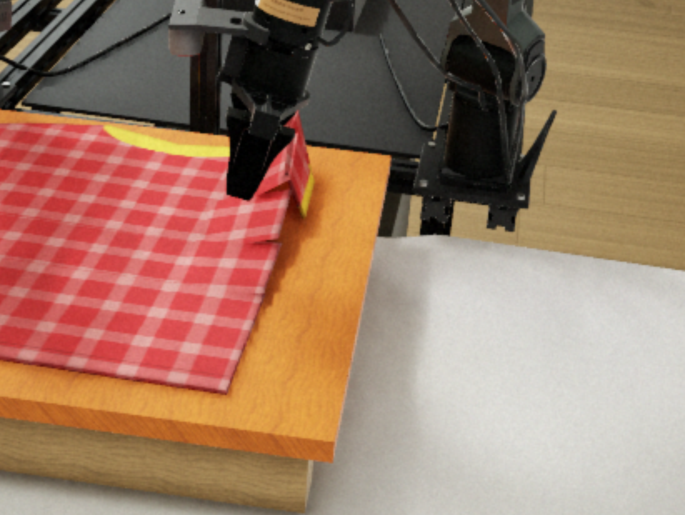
* **true distance the point at [530, 267] to the point at [75, 322]:** 52.3 cm
* **distance the point at [229, 315] to the point at [35, 429]:** 18.0 cm
* **true distance the point at [259, 237] to the point at [192, 50]:** 21.5 cm
* **the point at [35, 429] z distance from camera:** 99.4 cm
